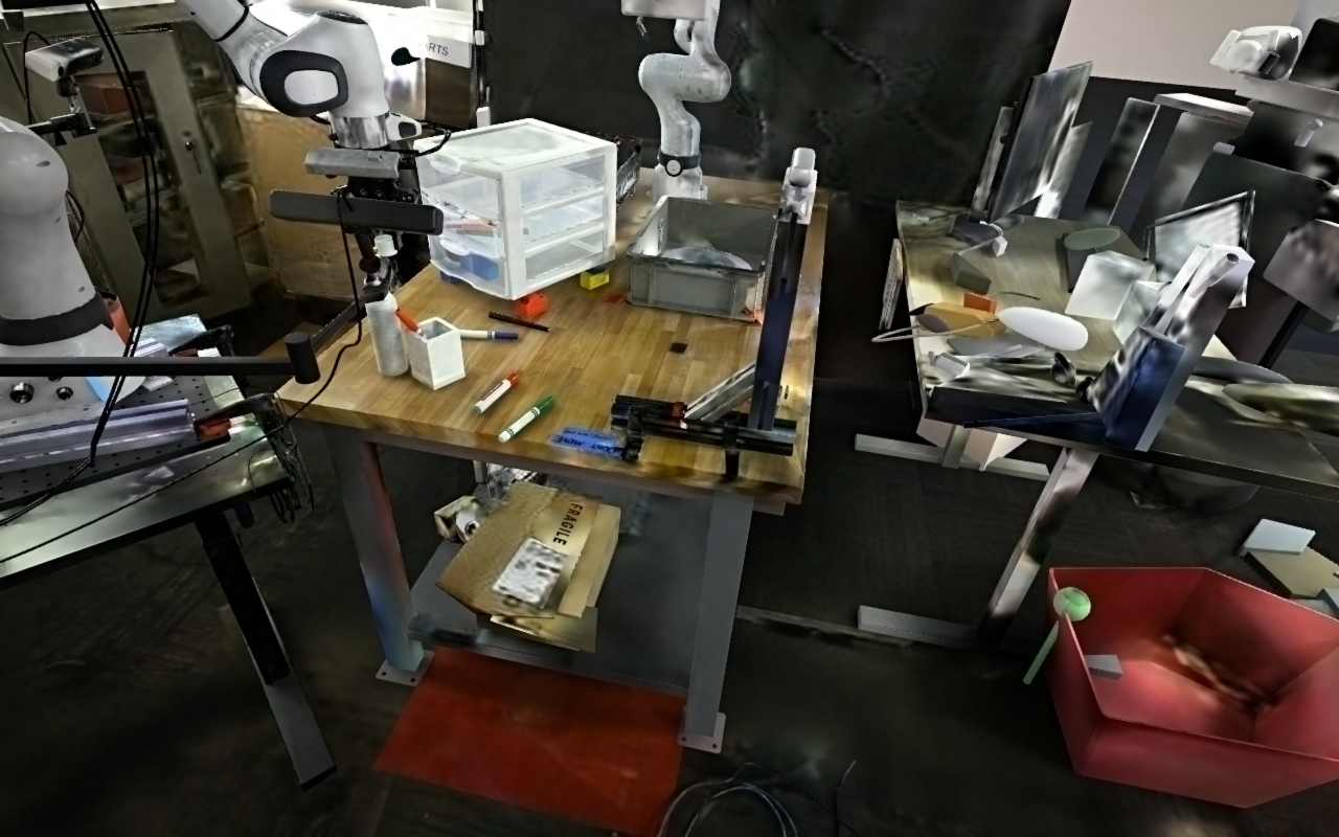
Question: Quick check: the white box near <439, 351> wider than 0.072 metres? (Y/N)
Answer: Y.

